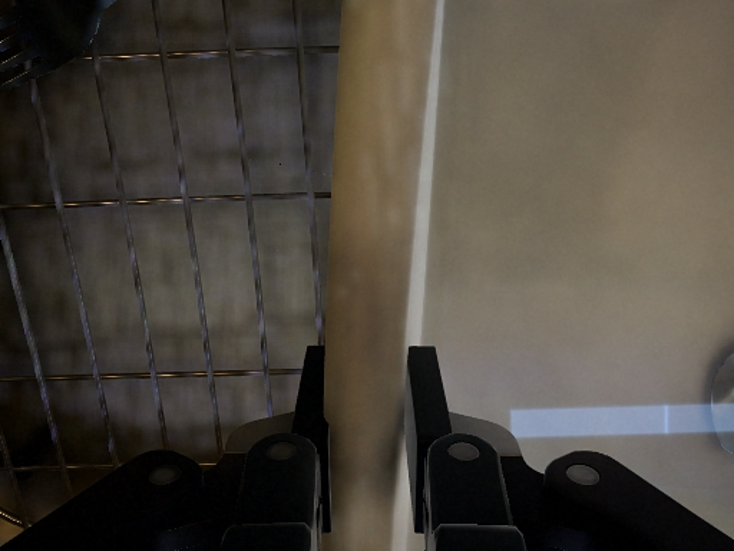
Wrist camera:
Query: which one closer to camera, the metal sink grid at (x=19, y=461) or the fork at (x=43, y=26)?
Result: The fork.
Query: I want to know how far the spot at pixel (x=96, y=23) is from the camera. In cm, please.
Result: 26.1 centimetres.
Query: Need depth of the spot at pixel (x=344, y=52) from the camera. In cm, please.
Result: 10.2 centimetres.
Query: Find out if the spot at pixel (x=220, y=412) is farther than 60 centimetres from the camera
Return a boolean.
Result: False
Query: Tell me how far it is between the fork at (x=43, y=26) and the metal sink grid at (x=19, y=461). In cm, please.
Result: 21.5 centimetres.
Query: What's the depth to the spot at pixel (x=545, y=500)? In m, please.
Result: 0.113 metres.
